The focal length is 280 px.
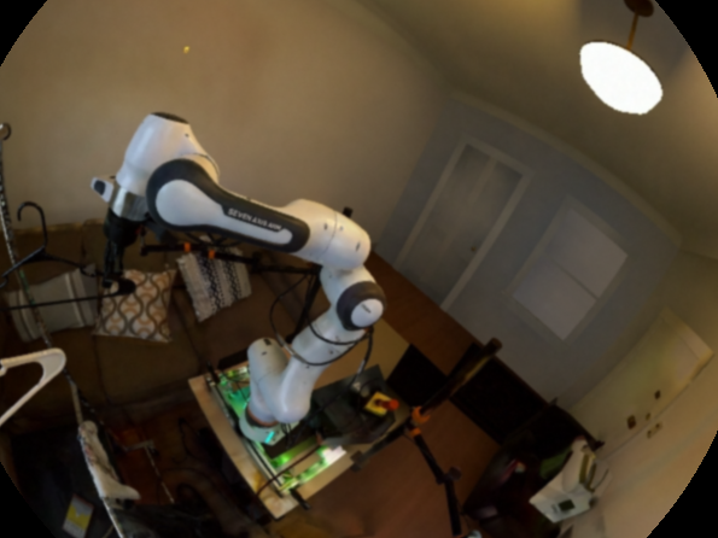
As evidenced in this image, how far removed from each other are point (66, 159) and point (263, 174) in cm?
153.8

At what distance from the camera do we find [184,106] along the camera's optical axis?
1.28 m

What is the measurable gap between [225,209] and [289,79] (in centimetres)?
189.9

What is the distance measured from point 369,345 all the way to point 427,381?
641 mm

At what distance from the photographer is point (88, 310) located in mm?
955

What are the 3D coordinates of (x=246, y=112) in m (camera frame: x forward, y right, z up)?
(1.632, -0.787, 1.103)

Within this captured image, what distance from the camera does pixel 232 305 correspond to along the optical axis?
1.65 metres

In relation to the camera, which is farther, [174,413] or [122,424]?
[174,413]

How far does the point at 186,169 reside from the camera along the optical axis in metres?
0.28

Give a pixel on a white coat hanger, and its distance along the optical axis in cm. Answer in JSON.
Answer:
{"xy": [53, 360], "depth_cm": 17.7}

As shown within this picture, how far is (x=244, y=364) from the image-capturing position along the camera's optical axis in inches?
42.27

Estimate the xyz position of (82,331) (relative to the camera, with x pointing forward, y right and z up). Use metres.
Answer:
(0.938, -1.488, -0.348)

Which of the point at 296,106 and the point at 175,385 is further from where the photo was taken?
the point at 296,106

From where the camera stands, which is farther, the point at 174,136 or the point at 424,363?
the point at 424,363

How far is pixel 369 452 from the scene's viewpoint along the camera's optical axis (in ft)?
2.81

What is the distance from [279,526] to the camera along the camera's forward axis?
1.01m

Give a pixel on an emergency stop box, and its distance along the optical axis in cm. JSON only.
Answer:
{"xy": [380, 405], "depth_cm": 95.8}

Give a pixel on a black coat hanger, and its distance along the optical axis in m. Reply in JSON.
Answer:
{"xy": [122, 290], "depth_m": 0.429}

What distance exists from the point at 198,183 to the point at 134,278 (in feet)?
4.30

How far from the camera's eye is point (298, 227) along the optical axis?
413 millimetres
